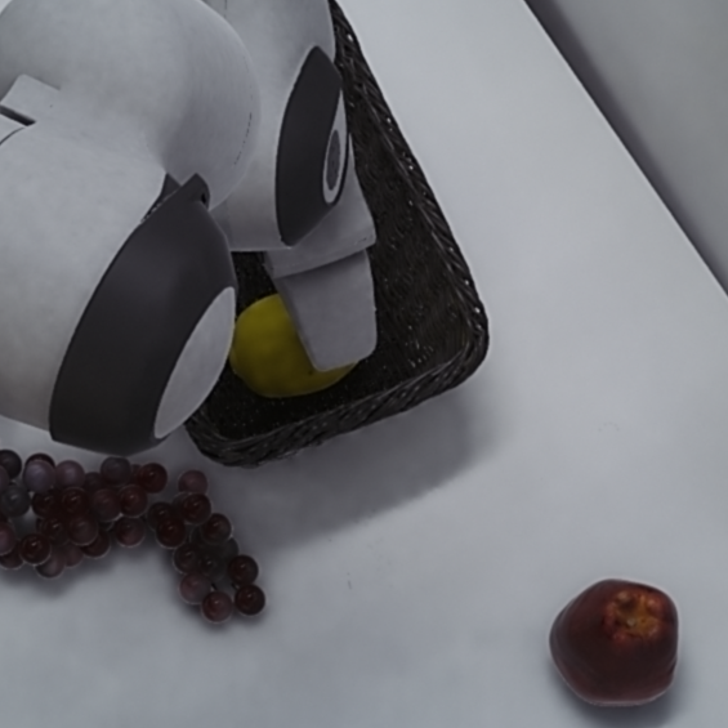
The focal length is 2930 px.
### For this image, determine the depth of the dark red apple at 588,644. Measure in m. Roughly is fine.
The depth is 1.7 metres.

### Who's farther from the camera here, the surface at 308,7 or the surface at 105,192?
the surface at 308,7

### Could you estimate how far the surface at 138,674 is from the camera, in m? Roughly is fine.
Close to 1.7 metres.

### From the camera, how far is the surface at 611,495, in m? Roughly is fine.
About 1.8 metres from the camera.

### What depth does the camera see the surface at 364,613 at, in m? Roughly is fine.
I'd estimate 1.8 metres.

